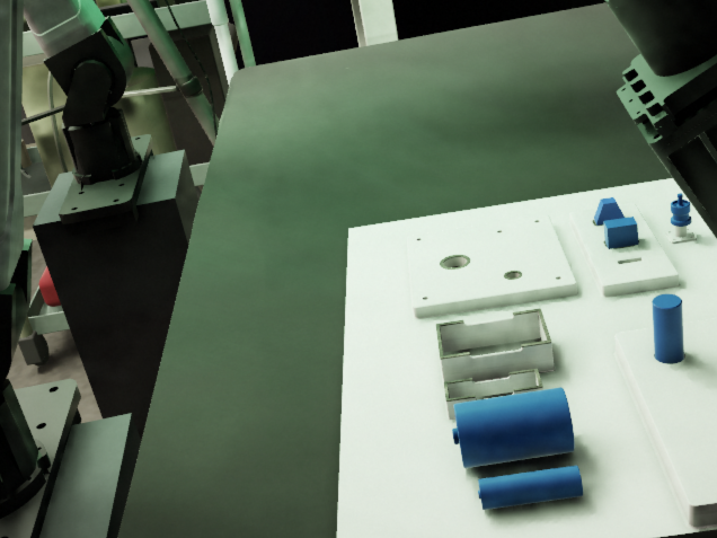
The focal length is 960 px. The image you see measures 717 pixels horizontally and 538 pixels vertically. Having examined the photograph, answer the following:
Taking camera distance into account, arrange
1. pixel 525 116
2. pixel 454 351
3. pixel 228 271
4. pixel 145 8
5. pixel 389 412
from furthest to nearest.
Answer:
1. pixel 145 8
2. pixel 525 116
3. pixel 228 271
4. pixel 454 351
5. pixel 389 412

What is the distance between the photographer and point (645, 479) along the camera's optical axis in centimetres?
47.2

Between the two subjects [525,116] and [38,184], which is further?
[38,184]

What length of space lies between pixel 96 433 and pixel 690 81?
0.407m

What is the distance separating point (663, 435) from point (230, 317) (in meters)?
0.340

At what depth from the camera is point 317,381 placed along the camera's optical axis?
2.009ft

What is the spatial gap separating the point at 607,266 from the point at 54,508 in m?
0.377

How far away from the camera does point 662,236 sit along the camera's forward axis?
68.5 centimetres

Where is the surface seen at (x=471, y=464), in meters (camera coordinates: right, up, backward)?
(0.058, -0.100, -0.491)

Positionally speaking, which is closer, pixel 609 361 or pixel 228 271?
pixel 609 361

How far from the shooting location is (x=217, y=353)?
665 mm

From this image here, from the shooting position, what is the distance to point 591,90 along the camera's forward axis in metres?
1.002

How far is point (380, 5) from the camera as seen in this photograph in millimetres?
2333

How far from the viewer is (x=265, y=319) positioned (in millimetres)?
694

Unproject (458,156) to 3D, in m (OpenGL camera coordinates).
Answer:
(0.095, 0.107, -0.906)

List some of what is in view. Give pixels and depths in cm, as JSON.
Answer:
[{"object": "thin blue cylinder", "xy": [534, 486], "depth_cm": 46.4}, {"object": "large blue cylinder", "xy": [541, 430], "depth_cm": 48.2}, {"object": "small blue cylinder", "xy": [671, 332], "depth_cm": 51.9}]

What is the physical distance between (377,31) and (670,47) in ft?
6.407

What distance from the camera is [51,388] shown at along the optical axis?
635mm
